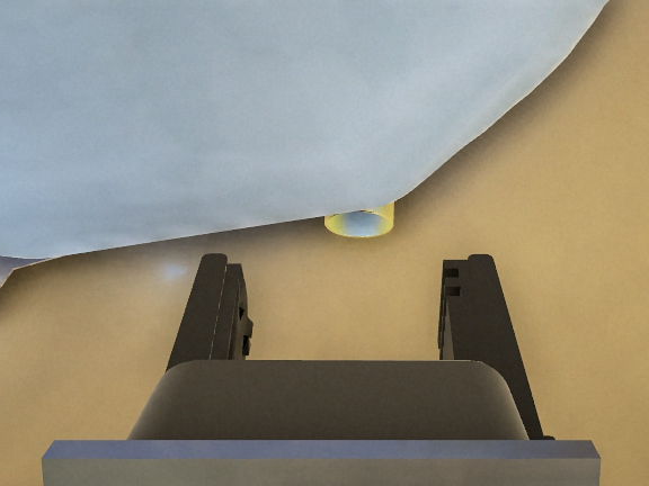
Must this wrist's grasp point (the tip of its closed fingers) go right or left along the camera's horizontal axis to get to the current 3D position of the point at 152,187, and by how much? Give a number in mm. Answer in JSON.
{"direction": "left", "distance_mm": 32}

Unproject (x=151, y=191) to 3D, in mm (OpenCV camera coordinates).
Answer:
(-29, -9, 158)

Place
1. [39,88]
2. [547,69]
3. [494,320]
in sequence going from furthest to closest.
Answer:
1. [547,69]
2. [39,88]
3. [494,320]

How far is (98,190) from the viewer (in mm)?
157

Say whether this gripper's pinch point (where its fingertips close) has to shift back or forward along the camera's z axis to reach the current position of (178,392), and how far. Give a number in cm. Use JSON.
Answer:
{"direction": "back", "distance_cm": 8.3}

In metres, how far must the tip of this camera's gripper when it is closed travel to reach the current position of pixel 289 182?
0.030

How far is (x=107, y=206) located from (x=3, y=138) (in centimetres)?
2.0

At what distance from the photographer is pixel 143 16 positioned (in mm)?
159

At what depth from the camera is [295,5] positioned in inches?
6.45

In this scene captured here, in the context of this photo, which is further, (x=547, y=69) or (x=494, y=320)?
(x=547, y=69)

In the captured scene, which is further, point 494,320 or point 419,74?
point 419,74

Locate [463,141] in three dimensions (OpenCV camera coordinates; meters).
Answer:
(0.026, -0.019, 0.172)

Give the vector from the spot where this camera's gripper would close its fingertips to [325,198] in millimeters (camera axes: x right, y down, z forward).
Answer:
(-3, -16, 24)

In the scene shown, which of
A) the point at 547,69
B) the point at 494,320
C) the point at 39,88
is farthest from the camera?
the point at 547,69

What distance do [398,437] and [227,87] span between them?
0.386 ft

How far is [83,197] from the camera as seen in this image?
0.157 metres

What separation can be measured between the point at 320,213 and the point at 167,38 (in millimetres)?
40

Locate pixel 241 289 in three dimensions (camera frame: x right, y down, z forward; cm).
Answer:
(-1.2, 0.7, 13.4)

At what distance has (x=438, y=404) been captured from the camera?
0.055 meters

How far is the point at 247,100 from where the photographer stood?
0.528 ft

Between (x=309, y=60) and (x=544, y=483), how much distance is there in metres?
0.126

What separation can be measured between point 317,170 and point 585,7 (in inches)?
2.56

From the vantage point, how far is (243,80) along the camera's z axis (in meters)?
0.161

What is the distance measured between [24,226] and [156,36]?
39 millimetres

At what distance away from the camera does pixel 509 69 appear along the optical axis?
0.567ft

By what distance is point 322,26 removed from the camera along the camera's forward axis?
16.4 cm
